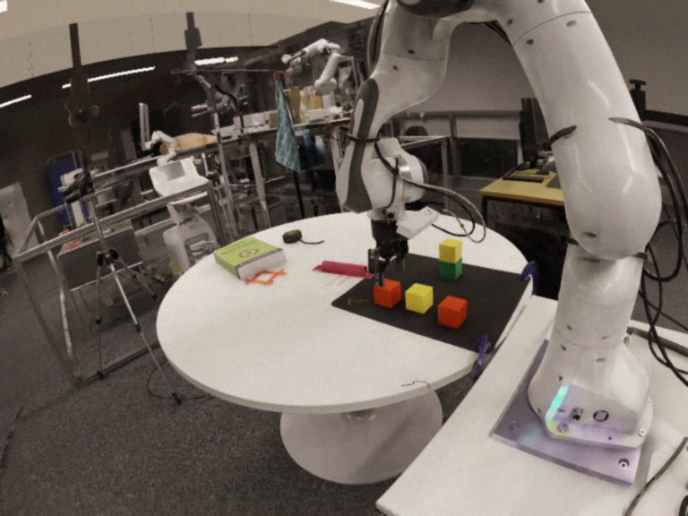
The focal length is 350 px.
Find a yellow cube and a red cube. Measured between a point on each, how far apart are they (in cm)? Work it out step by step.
Yellow cube: at (417, 303), depth ≈ 80.5 cm
Red cube: at (446, 317), depth ≈ 73.6 cm
Difference in the image plane ≈ 5.8 cm
Depth difference = 80.5 - 73.6 = 6.9 cm
Total distance = sqrt(difference in the image plane^2 + depth difference^2) = sqrt(5.8^2 + 6.9^2) = 9.0 cm
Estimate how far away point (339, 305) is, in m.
0.893
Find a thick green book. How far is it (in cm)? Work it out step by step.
Location: (245, 256)
Edges: (223, 267), (274, 246)
Size in pixels = sqrt((274 - 223)^2 + (267 - 246)^2) = 55 px
Actual size ≈ 19.9 cm
Depth = focal length * actual size / size in pixels = 350 * 19.9 / 55 = 126.6 cm
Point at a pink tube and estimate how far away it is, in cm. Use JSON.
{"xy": [339, 270], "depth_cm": 107.3}
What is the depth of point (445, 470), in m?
0.408
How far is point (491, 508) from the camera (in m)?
0.338
